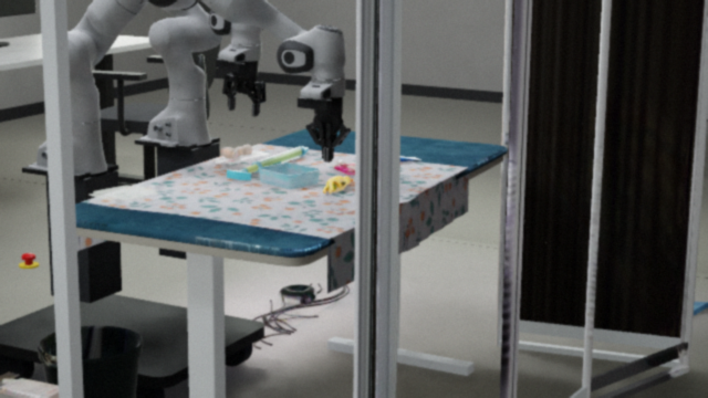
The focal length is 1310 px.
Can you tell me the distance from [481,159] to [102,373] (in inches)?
50.11

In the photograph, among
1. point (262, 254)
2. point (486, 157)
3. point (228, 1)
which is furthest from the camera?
point (486, 157)

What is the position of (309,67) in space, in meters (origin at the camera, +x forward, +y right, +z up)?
(3.337, -0.114, 0.334)

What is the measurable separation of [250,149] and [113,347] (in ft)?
2.316

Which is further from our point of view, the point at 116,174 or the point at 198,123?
the point at 198,123

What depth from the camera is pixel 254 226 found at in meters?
3.074

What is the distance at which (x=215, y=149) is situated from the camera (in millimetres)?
4085

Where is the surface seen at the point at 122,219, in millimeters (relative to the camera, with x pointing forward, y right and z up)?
(3124, -553, -49)

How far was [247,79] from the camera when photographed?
12.384 ft

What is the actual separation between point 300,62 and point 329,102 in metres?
0.130

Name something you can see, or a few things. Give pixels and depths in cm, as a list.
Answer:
- beige wooden toy (236,153): 379.3 cm
- clear blue plastic box (285,178): 344.5 cm
- yellow rubber chicken (335,185): 341.2 cm

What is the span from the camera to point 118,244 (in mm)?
3717

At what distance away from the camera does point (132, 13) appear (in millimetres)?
3497

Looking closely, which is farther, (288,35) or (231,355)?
(231,355)

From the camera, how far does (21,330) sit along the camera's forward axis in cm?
401.1

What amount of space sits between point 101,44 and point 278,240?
37.75 inches

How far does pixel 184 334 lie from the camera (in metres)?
3.986

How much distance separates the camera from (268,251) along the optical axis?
289.1 centimetres
